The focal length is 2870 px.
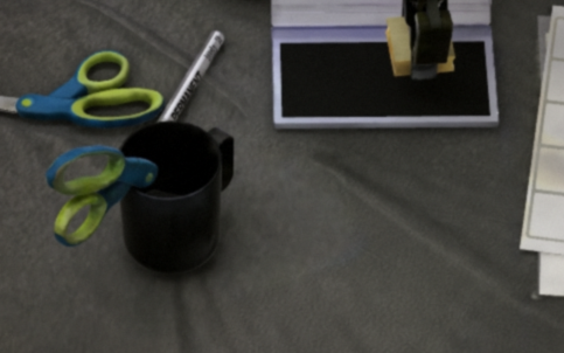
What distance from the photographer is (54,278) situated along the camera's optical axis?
91.48 inches

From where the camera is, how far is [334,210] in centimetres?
237.2

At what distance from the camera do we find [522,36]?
2.502 m

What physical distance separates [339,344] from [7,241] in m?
0.290

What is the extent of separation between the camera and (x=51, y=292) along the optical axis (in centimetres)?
231.4

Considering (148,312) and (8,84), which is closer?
(148,312)

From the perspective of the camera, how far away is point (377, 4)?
8.225 ft

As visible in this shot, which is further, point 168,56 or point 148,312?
point 168,56

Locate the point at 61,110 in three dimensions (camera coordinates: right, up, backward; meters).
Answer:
(-0.186, 0.056, -2.427)

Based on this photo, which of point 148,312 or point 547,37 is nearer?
point 148,312

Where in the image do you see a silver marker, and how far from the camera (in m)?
(188, 89), 2.443 m

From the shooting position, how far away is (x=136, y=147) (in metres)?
2.298

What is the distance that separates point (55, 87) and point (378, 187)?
0.297m

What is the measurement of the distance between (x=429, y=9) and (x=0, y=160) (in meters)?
0.386

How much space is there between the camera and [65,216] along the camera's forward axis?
2.196 metres

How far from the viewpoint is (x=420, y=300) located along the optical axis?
2310 millimetres

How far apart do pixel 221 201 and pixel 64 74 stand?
7.76 inches

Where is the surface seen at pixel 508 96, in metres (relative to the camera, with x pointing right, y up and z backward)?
(0.194, 0.068, -2.456)
